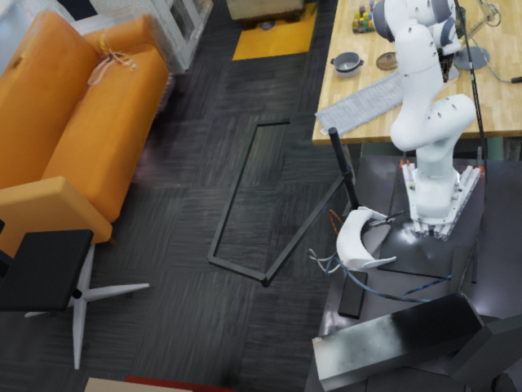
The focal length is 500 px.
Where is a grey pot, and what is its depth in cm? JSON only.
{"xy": [355, 61], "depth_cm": 241.3}
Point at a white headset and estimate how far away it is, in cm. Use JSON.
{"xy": [351, 242], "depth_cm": 170.9}
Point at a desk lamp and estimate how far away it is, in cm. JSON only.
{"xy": [485, 8], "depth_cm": 197.6}
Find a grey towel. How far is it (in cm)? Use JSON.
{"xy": [376, 94], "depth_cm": 224.5}
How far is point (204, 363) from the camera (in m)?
2.550
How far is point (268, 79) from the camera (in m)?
3.707
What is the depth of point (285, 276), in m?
2.703
